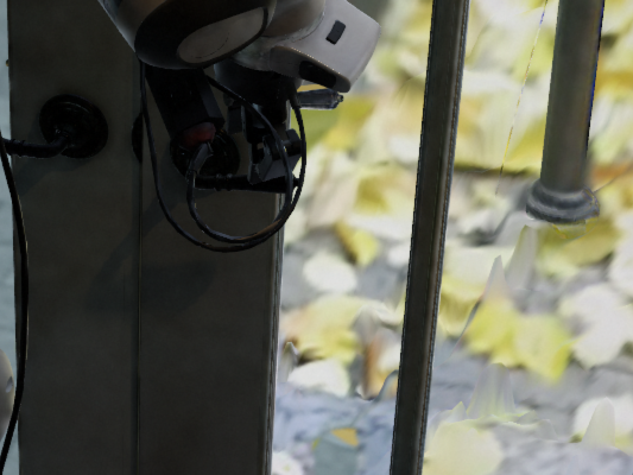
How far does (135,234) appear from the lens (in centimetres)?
213.1

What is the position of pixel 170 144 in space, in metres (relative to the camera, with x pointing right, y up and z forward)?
(-0.136, 0.087, 2.052)

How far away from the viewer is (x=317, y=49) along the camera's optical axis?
5.492 ft

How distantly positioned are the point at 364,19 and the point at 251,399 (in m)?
0.601

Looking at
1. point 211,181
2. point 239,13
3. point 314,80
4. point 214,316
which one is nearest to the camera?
point 239,13

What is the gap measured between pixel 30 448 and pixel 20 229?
3.338ft

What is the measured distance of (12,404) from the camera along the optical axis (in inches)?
55.75

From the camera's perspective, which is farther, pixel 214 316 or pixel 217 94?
pixel 214 316

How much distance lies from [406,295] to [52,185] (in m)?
0.358

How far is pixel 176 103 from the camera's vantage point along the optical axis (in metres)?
1.667

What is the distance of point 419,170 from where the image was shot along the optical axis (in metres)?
2.008

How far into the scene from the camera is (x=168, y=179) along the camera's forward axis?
2079mm

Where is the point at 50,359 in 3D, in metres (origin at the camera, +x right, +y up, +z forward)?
(-0.271, -0.124, 2.241)

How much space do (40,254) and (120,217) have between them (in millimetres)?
103

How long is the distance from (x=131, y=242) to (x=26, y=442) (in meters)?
0.298

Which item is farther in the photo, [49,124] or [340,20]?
[49,124]

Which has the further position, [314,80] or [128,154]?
[128,154]

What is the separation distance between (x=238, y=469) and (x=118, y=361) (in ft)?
0.545

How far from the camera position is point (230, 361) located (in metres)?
2.174

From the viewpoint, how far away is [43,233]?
7.086 feet

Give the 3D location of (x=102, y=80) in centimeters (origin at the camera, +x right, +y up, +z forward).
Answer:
(-19.9, 14.7, 204.8)

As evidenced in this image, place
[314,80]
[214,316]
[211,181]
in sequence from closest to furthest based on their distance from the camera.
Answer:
[314,80]
[211,181]
[214,316]

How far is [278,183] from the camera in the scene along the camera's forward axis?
196.9 cm
